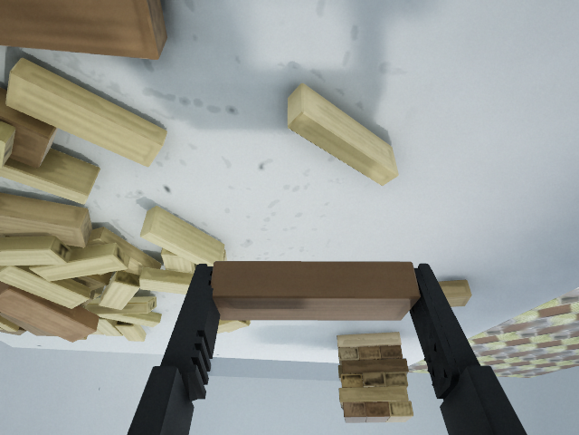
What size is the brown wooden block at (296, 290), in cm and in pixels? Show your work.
True size ~ 6.5 cm
Endpoints: (212, 290), (418, 290)
Apparent size = 418 - 212 = 206 px
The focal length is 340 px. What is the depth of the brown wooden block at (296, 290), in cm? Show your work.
Distance = focal length * true size / apparent size = 340 * 6.5 / 206 = 10.7 cm
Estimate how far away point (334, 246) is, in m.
0.219
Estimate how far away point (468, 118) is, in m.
0.136
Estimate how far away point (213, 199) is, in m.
0.180
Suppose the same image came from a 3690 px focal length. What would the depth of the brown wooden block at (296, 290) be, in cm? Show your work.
Distance = focal length * true size / apparent size = 3690 * 6.5 / 206 = 116.4 cm
